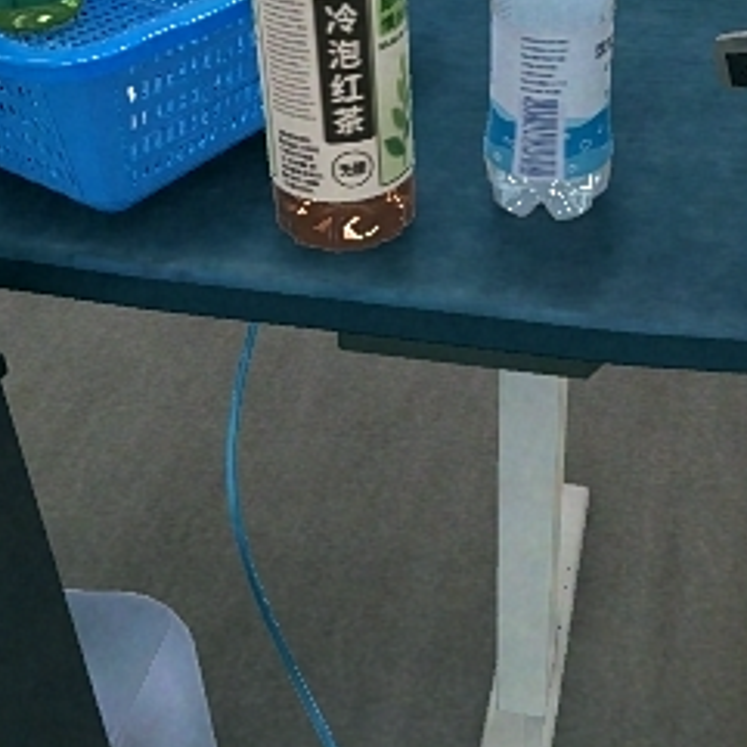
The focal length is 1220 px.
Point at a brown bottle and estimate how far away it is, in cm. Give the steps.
Location: (348, 79)
Edge pixels: (254, 31), (405, 24)
Span in the image = √((405 − 254)² + (31 − 24)²) = 151 px
Actual span ≈ 6.4 cm
Distance from the camera = focal length × actual span ÷ span in the image = 1220 × 6.4 ÷ 151 = 51.7 cm
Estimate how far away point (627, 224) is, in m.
0.59
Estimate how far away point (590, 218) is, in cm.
59.0
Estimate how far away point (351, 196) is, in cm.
54.2
